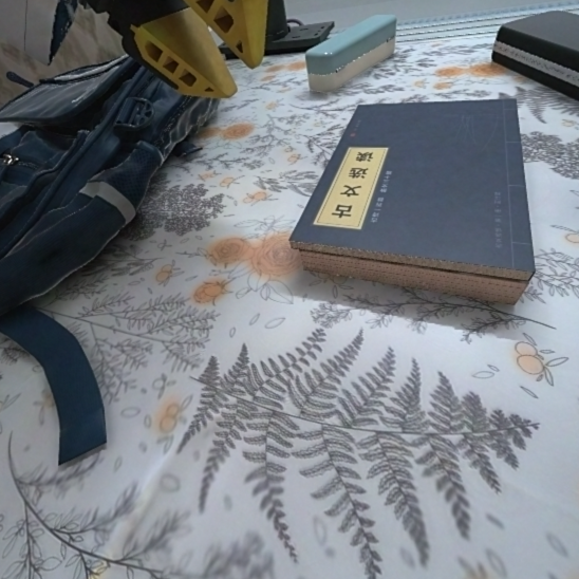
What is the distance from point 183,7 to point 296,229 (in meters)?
0.168

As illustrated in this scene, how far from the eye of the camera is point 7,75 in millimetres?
410

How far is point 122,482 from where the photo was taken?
0.480 ft

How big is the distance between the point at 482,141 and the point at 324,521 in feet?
0.814

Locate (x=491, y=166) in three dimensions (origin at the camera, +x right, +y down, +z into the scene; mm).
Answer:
(131, -80, 192)

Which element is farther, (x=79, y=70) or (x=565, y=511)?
(x=79, y=70)

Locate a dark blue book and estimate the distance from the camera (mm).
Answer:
(425, 181), 195 mm

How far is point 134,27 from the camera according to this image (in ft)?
0.585

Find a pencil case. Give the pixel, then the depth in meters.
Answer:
(356,58), 0.372 meters

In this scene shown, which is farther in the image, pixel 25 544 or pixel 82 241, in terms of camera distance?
pixel 82 241

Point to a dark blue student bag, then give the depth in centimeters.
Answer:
[110,137], 28.0 centimeters

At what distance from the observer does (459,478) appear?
0.122 m

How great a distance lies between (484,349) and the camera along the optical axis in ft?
0.492

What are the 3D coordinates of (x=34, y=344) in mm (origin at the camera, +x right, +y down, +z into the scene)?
(-167, 36, 203)

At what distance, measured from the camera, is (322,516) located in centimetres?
12.3

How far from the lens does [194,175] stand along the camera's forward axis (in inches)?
12.28

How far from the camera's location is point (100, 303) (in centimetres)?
22.3

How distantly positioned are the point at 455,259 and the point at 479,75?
0.311 meters

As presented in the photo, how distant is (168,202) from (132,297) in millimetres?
113

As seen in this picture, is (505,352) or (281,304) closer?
(505,352)
